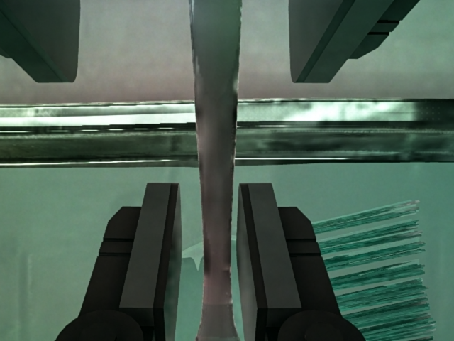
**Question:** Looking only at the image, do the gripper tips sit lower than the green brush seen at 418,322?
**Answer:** no

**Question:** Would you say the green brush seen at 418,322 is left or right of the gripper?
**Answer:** right

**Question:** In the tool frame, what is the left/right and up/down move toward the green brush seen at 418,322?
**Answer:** right: 0.081 meters, down: 0.081 meters

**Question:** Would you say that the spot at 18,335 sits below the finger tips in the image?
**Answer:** yes

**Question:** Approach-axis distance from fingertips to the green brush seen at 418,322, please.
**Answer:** 0.047 meters

